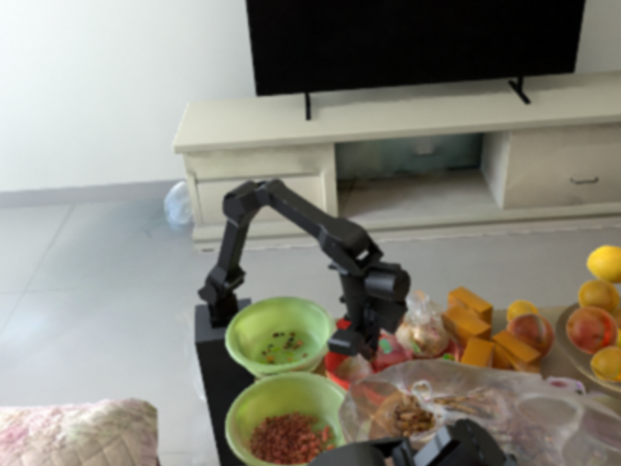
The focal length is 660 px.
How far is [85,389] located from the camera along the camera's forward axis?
6.674ft

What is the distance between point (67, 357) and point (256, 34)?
52.44 inches

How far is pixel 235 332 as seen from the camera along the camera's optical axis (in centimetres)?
142.4

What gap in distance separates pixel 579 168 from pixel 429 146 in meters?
0.616

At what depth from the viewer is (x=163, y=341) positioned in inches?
86.67

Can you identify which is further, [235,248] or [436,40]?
[436,40]

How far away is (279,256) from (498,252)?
841mm

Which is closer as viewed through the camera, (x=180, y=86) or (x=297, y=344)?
(x=297, y=344)

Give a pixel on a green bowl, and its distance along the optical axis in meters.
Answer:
[254, 340], 1.487 meters

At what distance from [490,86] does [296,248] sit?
103.4 cm

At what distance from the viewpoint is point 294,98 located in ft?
8.970

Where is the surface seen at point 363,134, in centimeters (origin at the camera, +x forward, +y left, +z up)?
(241.0, -19.1, 35.9)

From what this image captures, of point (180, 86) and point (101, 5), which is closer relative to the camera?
point (101, 5)

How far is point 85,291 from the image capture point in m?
2.472

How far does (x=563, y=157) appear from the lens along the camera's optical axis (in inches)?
98.40

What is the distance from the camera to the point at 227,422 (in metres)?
1.197

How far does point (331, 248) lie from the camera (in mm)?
1173

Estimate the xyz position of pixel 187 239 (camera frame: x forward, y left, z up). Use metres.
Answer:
(2.739, 0.514, -0.029)
